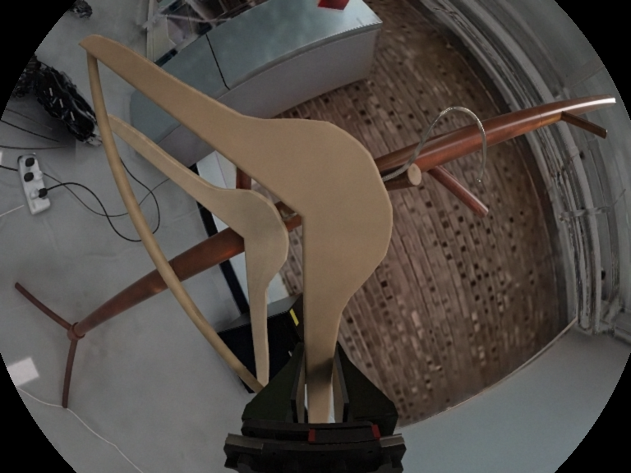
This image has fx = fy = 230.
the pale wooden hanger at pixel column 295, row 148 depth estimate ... 10.5 cm.
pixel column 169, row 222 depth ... 114.8 cm.
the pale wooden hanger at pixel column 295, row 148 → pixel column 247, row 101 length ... 127.1 cm.
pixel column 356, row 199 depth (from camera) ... 11.2 cm.
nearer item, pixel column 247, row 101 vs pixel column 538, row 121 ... Pixel column 538, row 121.
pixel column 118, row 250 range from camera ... 74.2 cm.
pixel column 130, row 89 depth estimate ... 99.5 cm.
